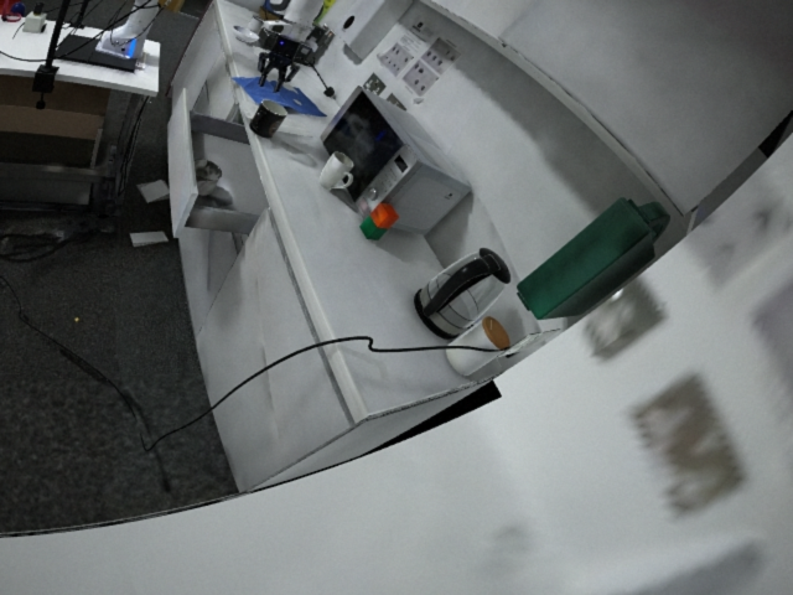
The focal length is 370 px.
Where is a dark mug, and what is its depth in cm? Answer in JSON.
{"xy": [271, 122], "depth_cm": 96.4}
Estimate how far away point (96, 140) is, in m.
1.04
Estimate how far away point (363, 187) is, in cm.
105.1
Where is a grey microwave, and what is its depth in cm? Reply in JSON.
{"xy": [390, 145], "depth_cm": 98.3}
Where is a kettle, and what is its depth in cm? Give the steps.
Pixel: (461, 309)
Edge pixels: (431, 319), (501, 259)
Size in the image = sqrt((501 - 431)**2 + (319 - 259)**2) = 92 px
Physical size ~ 23.4 cm
Distance from the camera = focal length * physical size / size in the image = 370 * 23.4 / 92 = 94.1 cm
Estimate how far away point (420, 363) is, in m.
0.84
